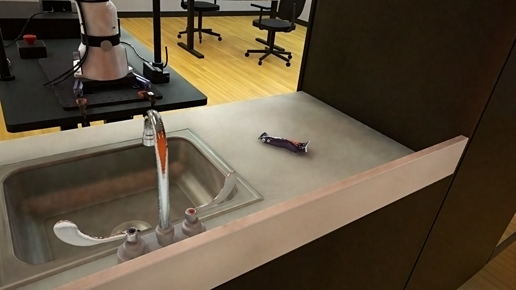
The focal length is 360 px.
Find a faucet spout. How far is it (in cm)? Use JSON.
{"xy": [151, 119], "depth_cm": 52.2}
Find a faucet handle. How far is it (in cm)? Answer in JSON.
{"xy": [75, 236], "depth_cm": 52.3}
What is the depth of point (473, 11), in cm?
84.0
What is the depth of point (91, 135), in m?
0.931
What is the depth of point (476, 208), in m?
1.250
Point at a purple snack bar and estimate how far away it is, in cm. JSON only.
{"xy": [280, 141], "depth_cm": 96.5}
